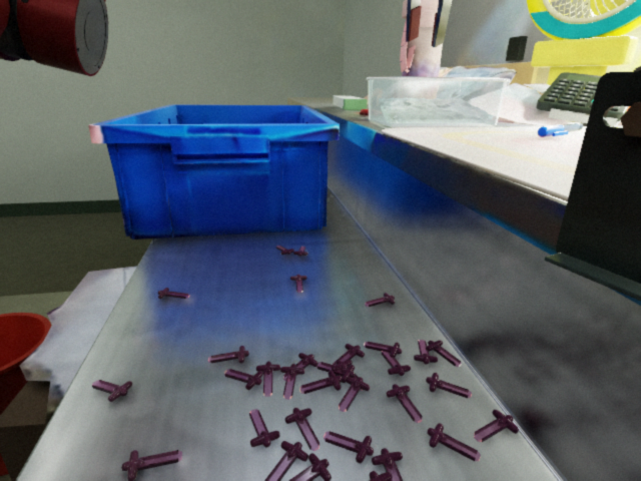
1. Compared with the small purple peg seen at [228, 356], is the clear plastic container seen at [396, 97] farther from the camera? Return a boolean.
true
2. Depth-wise, which is further back, the blue plastic bin seen at [215, 186] or the pen seen at [551, 132]?
blue plastic bin
3. With the point at [395, 343] as zero, what's the depth of the point at [542, 117]? I need it in cm. Digits only.
29.6
4. which is deeper the point at [132, 184] or the point at [599, 149]
point at [132, 184]
5. Camera distance of the point at [531, 215]? I need it in cm. Digits only.
22.2
6. Please determine how far apart the clear plastic container seen at [396, 97] and the small purple peg seen at [228, 356] are. I need it in cm. Digits only.
37.4
